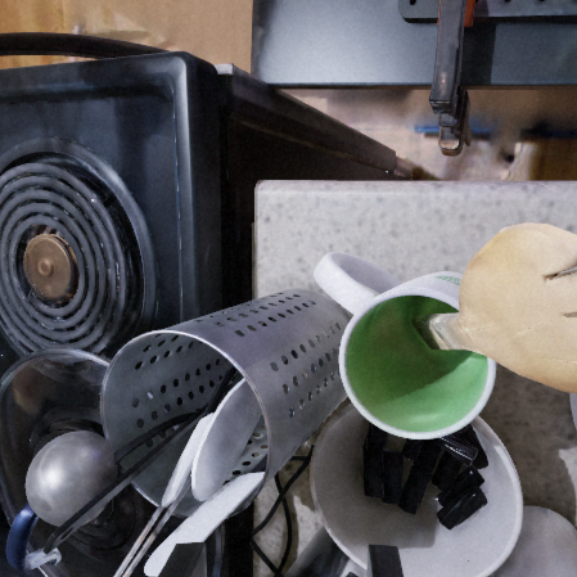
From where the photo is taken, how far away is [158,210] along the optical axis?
438 mm

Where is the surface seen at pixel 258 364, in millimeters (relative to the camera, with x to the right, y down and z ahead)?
(-16, 44, 280)

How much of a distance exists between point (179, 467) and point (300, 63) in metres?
0.379

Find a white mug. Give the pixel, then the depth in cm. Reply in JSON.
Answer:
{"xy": [427, 379], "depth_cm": 33.3}

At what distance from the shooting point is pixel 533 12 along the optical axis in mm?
384

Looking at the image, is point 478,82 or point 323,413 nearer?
point 323,413

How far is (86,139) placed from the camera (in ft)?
1.509

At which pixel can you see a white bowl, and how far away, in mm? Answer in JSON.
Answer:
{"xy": [366, 521], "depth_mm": 393}

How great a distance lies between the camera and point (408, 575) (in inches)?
13.99

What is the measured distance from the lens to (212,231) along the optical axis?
0.429m

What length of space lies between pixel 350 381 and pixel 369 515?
0.188 meters

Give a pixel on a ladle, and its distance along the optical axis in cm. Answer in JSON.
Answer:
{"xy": [88, 465], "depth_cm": 29.3}

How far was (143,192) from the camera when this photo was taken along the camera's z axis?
44.2 cm

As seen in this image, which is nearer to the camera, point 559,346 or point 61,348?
point 559,346

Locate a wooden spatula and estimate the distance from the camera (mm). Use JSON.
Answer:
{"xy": [541, 345], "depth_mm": 158}

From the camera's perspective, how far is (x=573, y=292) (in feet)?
0.402

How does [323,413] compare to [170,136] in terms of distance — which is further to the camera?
[170,136]

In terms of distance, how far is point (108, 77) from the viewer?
0.423 m

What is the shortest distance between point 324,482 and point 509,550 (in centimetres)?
14.4

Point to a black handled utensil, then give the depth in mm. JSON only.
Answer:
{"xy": [190, 422], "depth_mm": 339}

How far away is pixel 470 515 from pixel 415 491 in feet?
0.157

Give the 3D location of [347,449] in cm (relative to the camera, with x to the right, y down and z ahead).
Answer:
(5.1, 13.8, 40.6)
